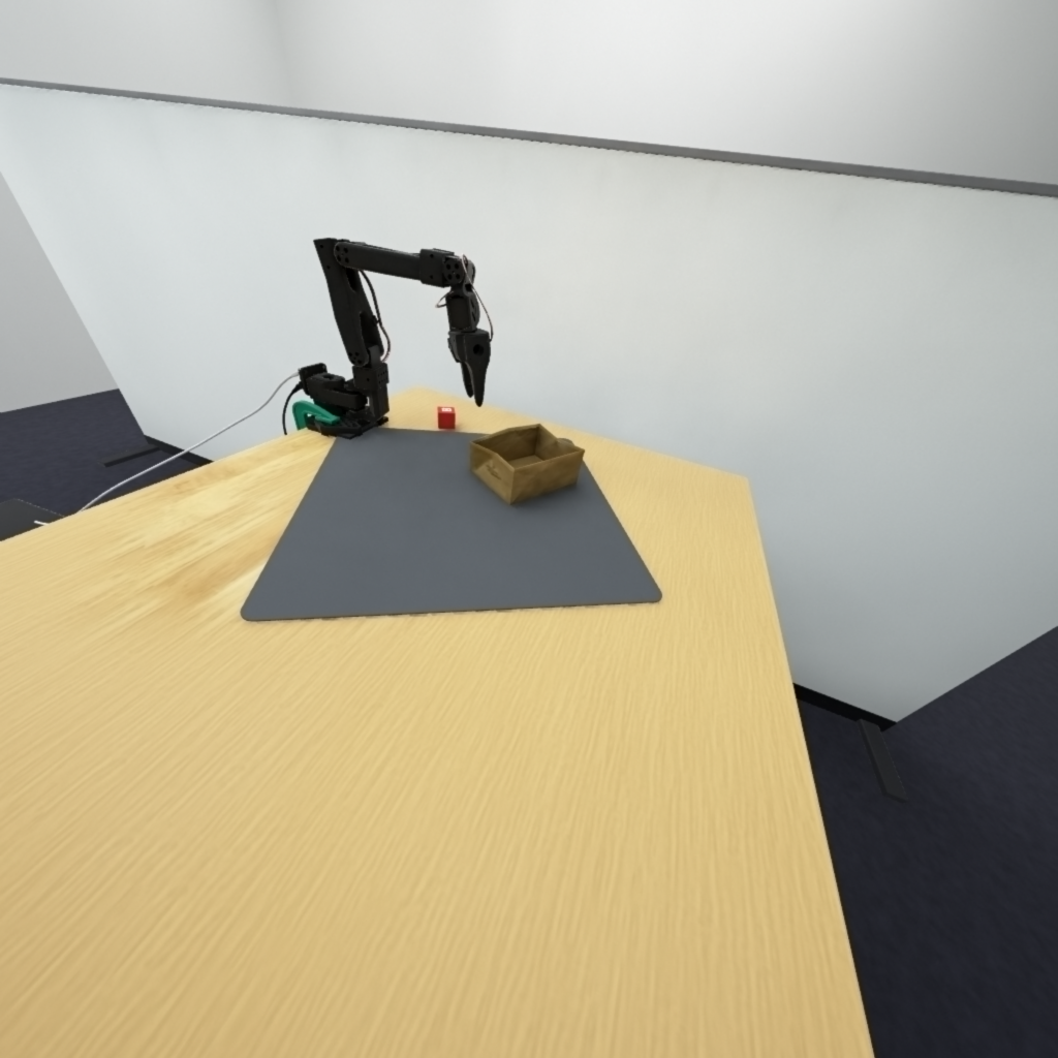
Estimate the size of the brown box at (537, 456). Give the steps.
Physical span ≈ 14.9 cm
Edge pixels: (476, 477), (574, 445)
Span in the image = √((574 - 476)² + (477 - 445)²) = 103 px
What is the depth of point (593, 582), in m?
0.385
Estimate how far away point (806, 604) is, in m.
0.977
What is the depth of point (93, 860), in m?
0.182
